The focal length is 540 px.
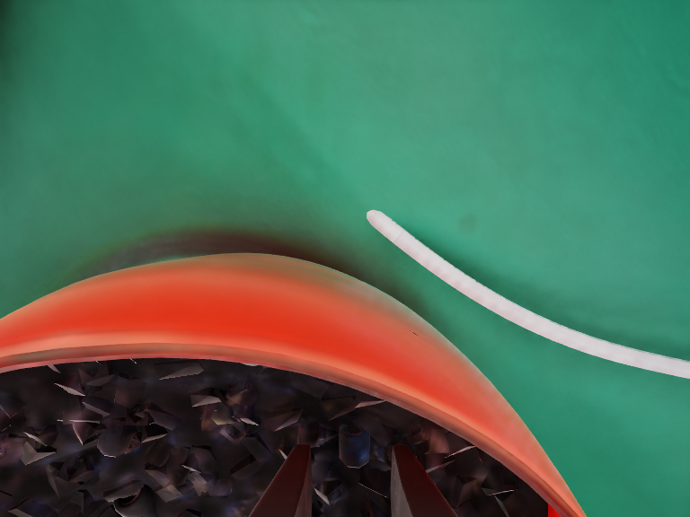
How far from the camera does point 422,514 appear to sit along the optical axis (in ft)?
0.270

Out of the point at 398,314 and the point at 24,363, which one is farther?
the point at 398,314

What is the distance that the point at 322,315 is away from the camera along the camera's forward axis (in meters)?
0.087

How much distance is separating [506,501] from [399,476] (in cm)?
3.8

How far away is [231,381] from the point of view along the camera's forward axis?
11.3cm

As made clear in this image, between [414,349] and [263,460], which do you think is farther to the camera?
[263,460]

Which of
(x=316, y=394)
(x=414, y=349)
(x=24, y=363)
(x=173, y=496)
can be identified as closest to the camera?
(x=24, y=363)

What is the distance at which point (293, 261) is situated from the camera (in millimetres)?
129

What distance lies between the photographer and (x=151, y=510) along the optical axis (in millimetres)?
138

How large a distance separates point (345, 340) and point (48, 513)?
0.102m

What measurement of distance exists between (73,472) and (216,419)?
0.039 meters

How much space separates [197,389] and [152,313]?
4.5 centimetres

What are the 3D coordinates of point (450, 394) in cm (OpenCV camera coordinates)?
(1.6, 2.1, 8.1)

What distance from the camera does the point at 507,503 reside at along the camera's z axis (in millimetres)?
119

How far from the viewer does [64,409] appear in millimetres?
116

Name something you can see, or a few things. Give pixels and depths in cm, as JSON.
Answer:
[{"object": "loose black sleeve", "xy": [358, 454], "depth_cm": 11.8}, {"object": "dark flake", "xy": [146, 500], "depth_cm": 13.5}]

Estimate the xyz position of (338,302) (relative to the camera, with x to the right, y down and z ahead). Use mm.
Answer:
(-1, 8, 97)

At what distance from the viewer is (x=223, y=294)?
0.086 metres
